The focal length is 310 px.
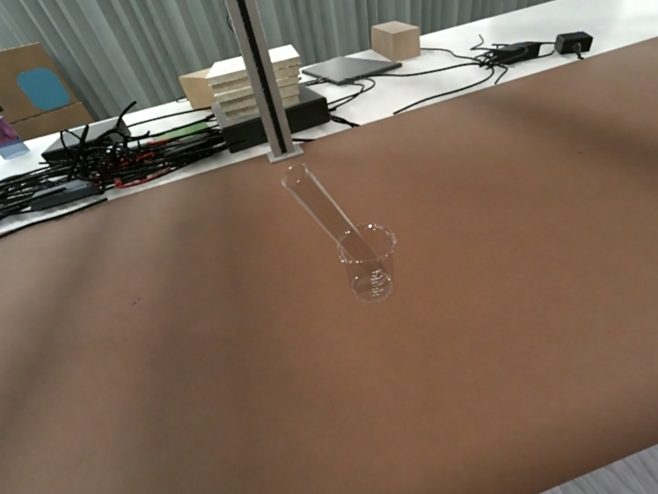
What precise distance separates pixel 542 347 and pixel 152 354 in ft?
1.061

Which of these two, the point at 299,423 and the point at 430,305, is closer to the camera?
the point at 299,423

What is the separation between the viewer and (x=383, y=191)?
0.418m

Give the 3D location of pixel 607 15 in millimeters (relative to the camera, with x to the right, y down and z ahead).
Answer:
(875, -727, 957)

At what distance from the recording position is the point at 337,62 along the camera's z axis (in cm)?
105.9

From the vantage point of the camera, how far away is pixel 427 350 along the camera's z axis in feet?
0.777

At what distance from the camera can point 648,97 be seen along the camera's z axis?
487 mm

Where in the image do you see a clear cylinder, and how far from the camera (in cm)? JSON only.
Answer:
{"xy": [314, 195], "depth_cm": 19.4}

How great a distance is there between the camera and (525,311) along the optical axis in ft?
0.810

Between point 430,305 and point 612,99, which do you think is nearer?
point 430,305

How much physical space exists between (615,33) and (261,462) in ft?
3.994

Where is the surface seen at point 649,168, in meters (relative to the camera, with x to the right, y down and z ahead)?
(0.372, -0.091, 0.353)

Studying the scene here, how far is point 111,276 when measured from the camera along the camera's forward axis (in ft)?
1.255

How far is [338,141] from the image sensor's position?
0.575 m

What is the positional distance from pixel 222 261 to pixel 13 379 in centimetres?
21.4

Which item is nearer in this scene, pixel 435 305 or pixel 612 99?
pixel 435 305

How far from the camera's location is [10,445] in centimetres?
24.1

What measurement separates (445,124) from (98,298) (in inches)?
22.89
